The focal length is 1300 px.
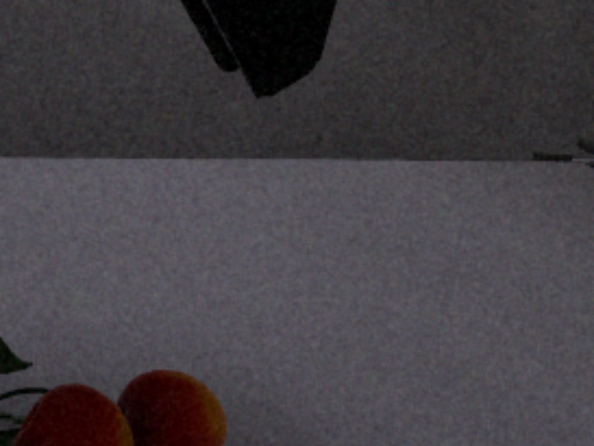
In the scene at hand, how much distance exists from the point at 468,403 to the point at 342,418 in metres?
0.038

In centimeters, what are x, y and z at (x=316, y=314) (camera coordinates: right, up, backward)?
(0.6, -2.8, -39.6)

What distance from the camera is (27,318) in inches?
14.41

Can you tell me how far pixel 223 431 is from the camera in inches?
10.58

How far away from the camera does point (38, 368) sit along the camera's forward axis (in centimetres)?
32.8

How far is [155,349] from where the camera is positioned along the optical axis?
0.351 m

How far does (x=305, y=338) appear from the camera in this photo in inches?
14.67

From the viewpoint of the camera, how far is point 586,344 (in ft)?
1.285

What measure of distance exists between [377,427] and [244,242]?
0.172 meters

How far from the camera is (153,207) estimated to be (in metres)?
0.515

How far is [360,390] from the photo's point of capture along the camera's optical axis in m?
0.335

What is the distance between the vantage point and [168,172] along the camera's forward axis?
584mm

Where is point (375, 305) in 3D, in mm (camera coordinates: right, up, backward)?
(25, -26, -411)

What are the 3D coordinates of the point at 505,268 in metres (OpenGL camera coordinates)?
(0.074, -0.017, -0.471)
